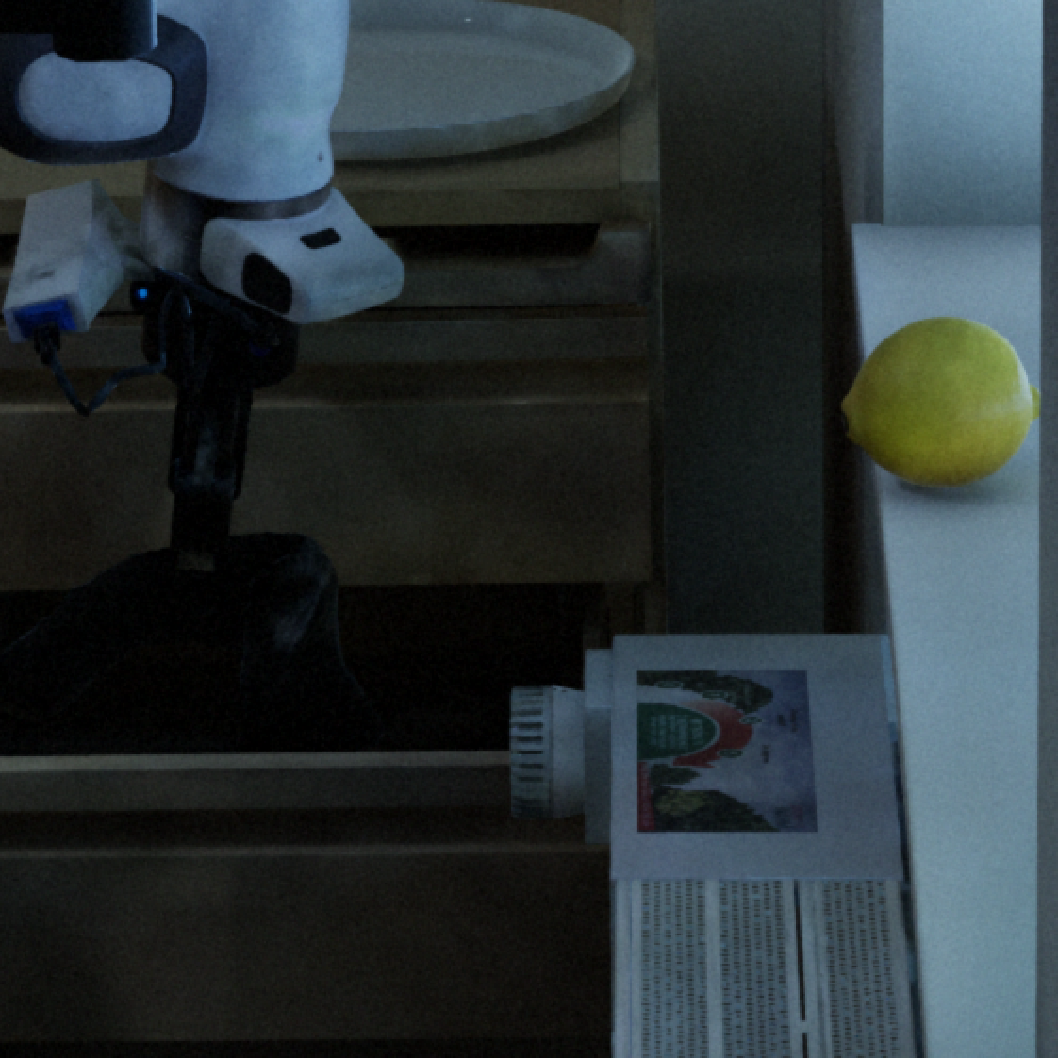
| grip width for the yellow lemon | 0.07 m |
| nearest pick (the yellow lemon, the white plate seen at <462, 59>) | The yellow lemon |
